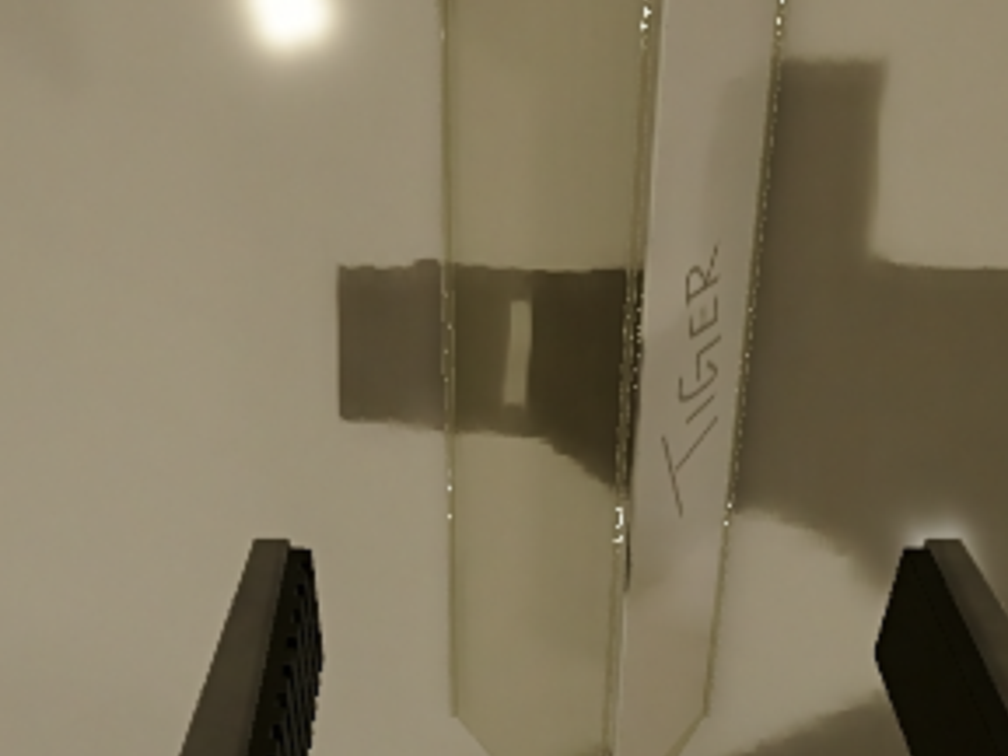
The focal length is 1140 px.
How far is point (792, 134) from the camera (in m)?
0.21
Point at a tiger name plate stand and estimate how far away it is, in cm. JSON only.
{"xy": [635, 78], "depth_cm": 16.4}
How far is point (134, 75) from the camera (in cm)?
21.0
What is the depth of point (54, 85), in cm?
21.1
